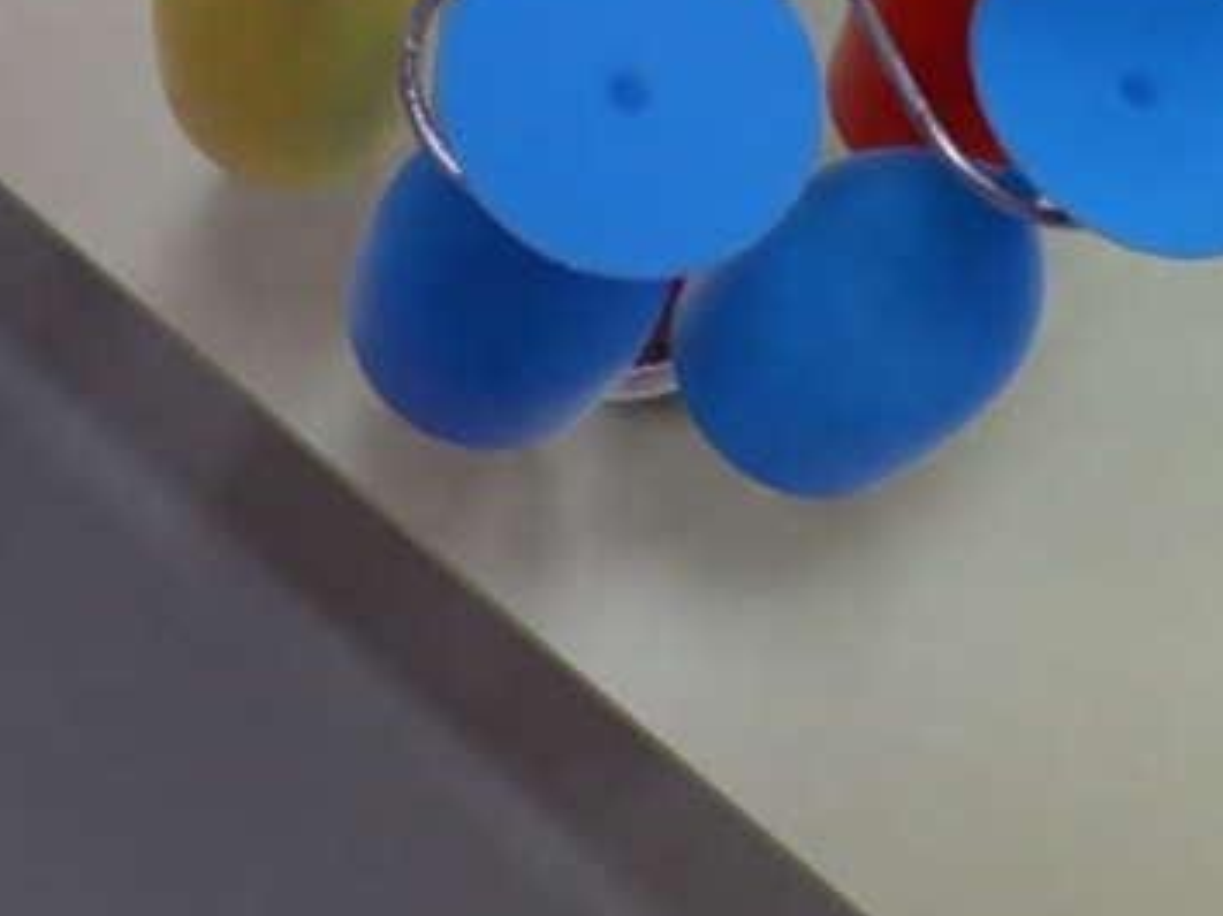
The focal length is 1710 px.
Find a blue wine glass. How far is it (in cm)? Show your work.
Location: (658, 115)
Opposite edges: (435, 48), (669, 283)
Apparent span = sqrt((669 - 435)^2 + (283 - 48)^2) = 332 px
Actual span ≈ 6.2 cm
Depth = focal length * actual span / apparent span = 1710 * 6.2 / 332 = 31.9 cm
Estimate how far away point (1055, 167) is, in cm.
32.7
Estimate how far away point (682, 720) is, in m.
0.60
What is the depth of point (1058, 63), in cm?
33.8
